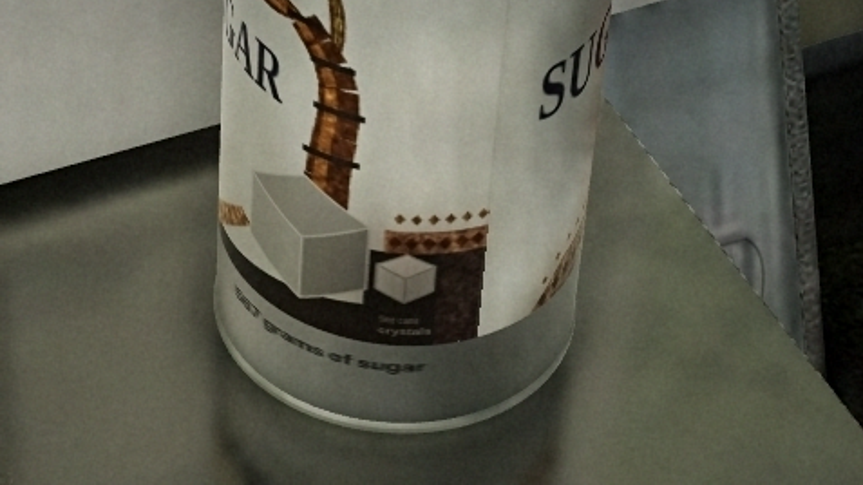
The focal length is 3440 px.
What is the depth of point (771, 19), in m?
1.247
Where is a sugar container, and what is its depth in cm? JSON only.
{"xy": [393, 100], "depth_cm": 64.8}
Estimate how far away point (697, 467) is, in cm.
70.8
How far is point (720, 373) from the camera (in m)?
0.729
